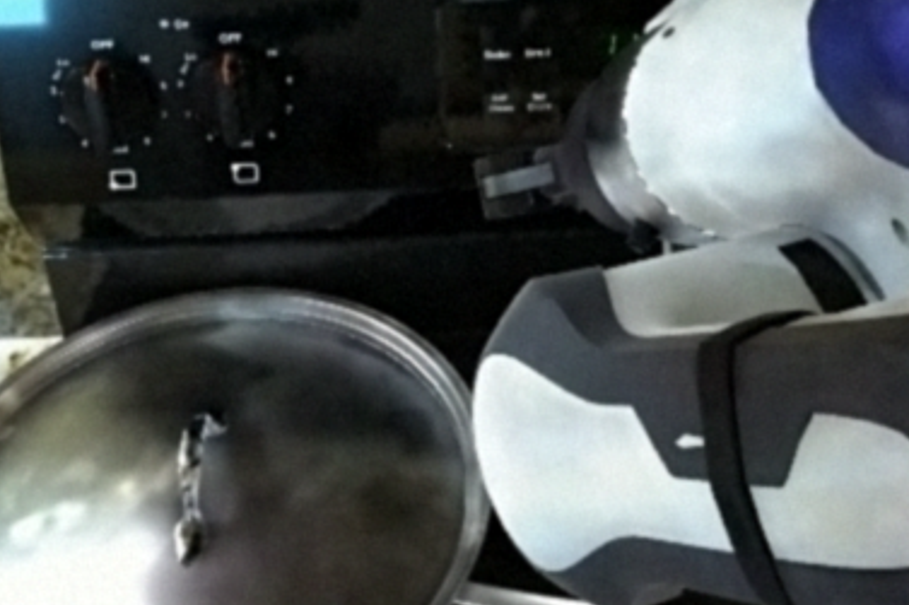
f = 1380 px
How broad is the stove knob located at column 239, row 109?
50 mm or so.
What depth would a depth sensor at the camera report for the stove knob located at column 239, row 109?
777 mm or so.
